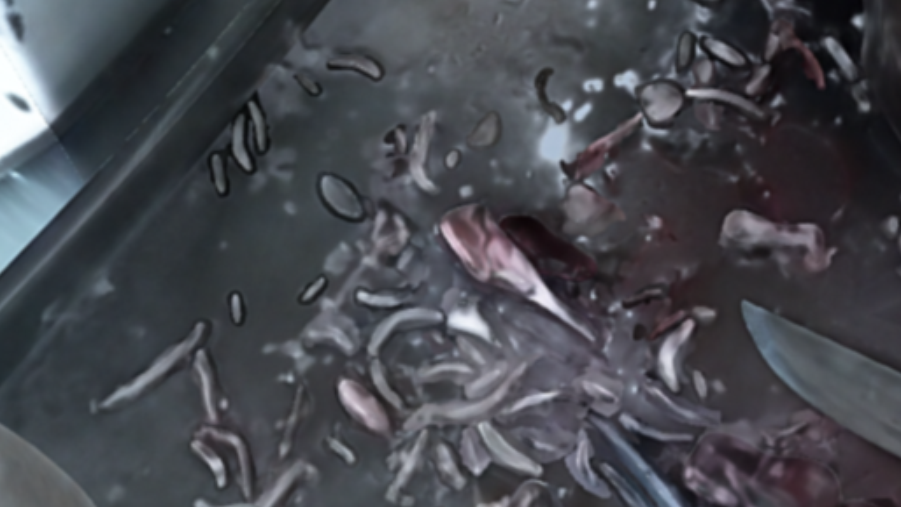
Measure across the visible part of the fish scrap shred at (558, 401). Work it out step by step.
Actual size: about 5.5 cm
Endpoints: (505, 404), (593, 400)
Apparent size = sqrt((593 - 505)^2 + (404 - 400)^2) = 88 px
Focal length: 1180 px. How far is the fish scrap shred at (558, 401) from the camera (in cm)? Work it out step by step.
Distance from the camera = focal length * actual size / apparent size = 1180 * 5.5 / 88 = 73.8 cm
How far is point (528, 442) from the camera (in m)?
0.71
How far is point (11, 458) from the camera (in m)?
0.35
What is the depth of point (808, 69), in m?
0.87
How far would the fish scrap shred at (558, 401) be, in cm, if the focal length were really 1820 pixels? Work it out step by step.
Distance from the camera = focal length * actual size / apparent size = 1820 * 5.5 / 88 = 113.8 cm
